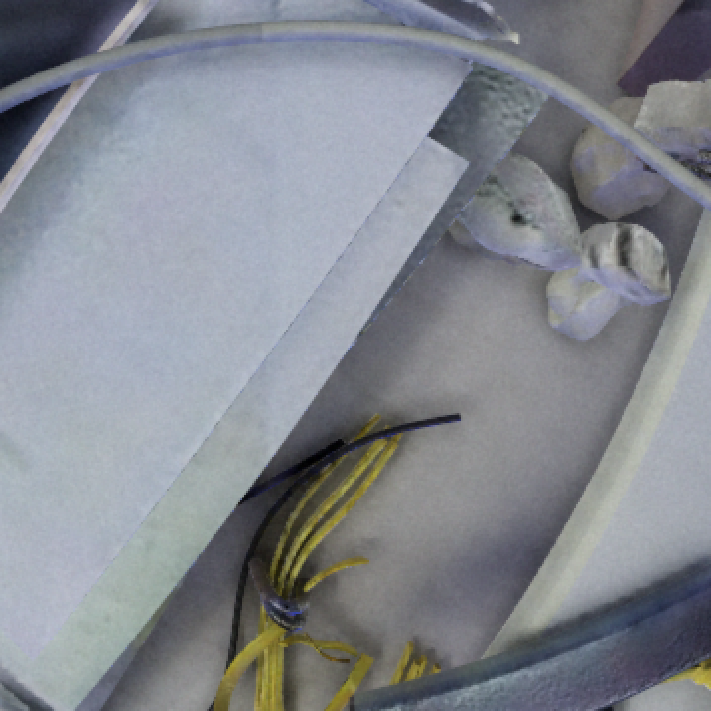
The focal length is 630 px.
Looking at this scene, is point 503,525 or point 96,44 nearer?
point 96,44

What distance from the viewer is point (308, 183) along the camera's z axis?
14.6 cm

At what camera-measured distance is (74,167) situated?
146mm

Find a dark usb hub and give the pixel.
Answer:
(483,710)

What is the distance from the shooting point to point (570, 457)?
0.774ft

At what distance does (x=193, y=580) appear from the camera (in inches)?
9.05

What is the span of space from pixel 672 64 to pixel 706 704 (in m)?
0.231

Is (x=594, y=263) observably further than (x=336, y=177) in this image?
Yes

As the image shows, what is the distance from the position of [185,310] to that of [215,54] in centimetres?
6.7

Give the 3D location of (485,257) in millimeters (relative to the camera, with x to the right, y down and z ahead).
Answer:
(51, -37, 237)

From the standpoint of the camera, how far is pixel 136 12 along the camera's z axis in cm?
13.0

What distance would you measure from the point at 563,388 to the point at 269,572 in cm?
13.0

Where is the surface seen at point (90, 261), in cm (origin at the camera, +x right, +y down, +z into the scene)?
(-6.6, -2.3, 14.6)

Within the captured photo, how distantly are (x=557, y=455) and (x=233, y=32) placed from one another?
189 millimetres

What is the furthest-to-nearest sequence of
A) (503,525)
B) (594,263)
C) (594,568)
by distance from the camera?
(503,525) > (594,263) > (594,568)

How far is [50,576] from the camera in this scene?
0.483ft

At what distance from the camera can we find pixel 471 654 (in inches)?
9.11

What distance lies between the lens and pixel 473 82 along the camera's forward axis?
17.4 cm
